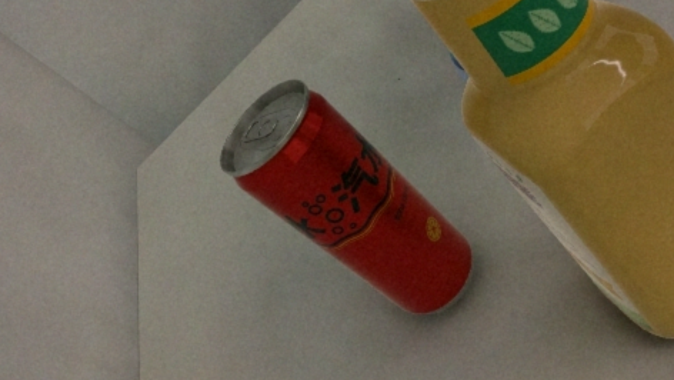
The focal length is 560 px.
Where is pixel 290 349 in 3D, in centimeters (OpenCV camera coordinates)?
(-3.1, 10.8, 38.8)

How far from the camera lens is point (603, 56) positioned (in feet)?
0.493

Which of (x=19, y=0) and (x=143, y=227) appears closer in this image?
(x=143, y=227)

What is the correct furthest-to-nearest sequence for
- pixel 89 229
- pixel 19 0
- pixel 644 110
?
pixel 19 0 → pixel 89 229 → pixel 644 110

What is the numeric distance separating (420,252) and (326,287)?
0.131m

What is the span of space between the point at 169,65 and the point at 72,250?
0.454 m

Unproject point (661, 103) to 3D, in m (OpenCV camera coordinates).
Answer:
(0.092, -0.024, 0.154)

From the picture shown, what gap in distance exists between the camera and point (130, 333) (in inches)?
21.25

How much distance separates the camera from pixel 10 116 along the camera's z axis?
681 mm

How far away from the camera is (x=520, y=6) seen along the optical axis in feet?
0.453

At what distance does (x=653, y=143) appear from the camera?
6.30 inches

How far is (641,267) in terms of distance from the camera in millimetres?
189

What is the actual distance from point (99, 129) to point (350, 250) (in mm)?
690

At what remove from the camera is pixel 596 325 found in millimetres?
254

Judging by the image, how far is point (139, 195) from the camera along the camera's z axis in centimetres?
77.3

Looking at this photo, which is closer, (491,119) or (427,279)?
(491,119)

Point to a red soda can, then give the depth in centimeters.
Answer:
(389, 236), 27.3 centimeters

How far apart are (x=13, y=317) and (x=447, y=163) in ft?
1.136
